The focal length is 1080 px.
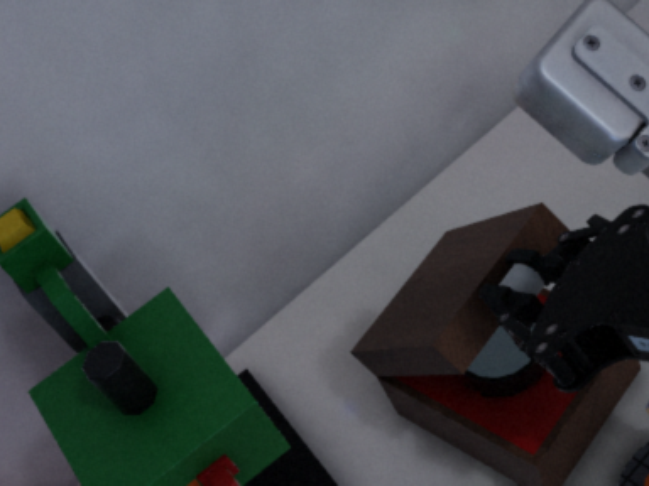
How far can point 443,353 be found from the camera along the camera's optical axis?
1.721ft

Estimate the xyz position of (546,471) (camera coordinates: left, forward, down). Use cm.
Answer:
(-11.9, 57.8, 12.3)

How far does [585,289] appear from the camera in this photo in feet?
1.540

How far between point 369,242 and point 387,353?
187 mm

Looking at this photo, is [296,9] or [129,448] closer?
[129,448]

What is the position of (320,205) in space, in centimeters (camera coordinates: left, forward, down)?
(0.3, 71.7, -2.5)

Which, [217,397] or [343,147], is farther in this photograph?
[343,147]

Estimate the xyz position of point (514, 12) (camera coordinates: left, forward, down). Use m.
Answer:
(-0.130, 0.736, -0.158)

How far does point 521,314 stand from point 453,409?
116 millimetres

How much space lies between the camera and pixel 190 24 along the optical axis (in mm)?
584

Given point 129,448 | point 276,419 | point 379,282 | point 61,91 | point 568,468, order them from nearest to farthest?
1. point 129,448
2. point 61,91
3. point 568,468
4. point 276,419
5. point 379,282

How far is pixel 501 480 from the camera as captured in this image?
617mm

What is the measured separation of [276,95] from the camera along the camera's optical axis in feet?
2.119

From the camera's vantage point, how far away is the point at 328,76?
66.3 centimetres

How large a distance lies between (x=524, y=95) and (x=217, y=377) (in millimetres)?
218

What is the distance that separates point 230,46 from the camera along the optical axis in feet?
1.993

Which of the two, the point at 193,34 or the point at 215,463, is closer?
the point at 215,463

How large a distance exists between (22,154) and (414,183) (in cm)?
29.8

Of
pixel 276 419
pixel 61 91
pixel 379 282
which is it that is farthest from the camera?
pixel 379 282

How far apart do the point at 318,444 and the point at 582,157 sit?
1.154ft

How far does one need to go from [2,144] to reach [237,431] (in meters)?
0.192

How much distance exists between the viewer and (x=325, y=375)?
701 mm

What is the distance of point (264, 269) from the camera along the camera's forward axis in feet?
2.350
